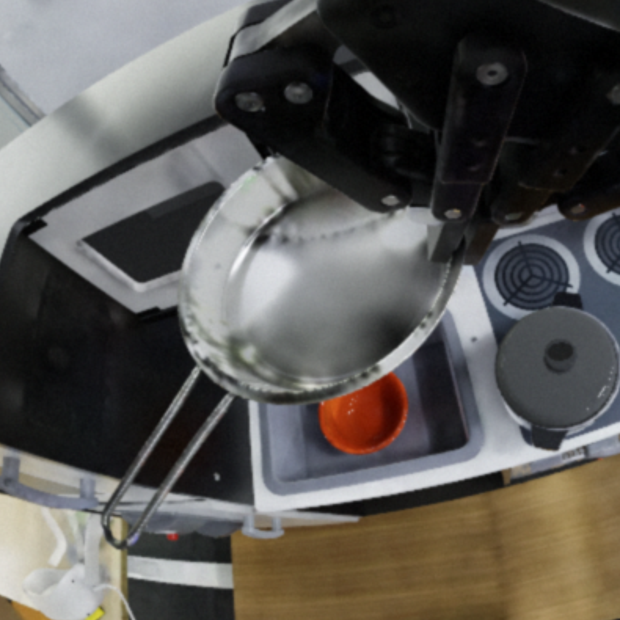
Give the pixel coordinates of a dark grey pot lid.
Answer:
[540, 386]

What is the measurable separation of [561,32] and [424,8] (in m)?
0.02

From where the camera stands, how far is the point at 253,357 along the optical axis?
196 mm

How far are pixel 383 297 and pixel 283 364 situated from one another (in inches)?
1.92

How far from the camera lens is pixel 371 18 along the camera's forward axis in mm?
63

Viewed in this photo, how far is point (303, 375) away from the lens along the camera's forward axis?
0.18 m

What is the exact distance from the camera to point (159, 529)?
0.53m

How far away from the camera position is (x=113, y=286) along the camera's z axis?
0.37 metres

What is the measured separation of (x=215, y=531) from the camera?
656 mm

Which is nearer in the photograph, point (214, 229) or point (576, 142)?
point (576, 142)

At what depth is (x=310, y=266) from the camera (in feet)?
0.67

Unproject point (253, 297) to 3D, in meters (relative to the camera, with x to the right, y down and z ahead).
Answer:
(-0.026, -0.006, 0.211)

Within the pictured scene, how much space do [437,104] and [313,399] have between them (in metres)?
0.10

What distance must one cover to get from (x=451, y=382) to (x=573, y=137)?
0.51 meters

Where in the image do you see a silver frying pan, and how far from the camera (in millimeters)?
(325, 300), 193 millimeters

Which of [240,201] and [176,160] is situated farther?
[176,160]

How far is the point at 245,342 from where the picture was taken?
201mm

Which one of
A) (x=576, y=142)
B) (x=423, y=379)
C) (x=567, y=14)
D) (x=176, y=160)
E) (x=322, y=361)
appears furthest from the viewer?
(x=423, y=379)

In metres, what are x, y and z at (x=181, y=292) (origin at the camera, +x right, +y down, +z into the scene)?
(-0.055, -0.007, 0.196)
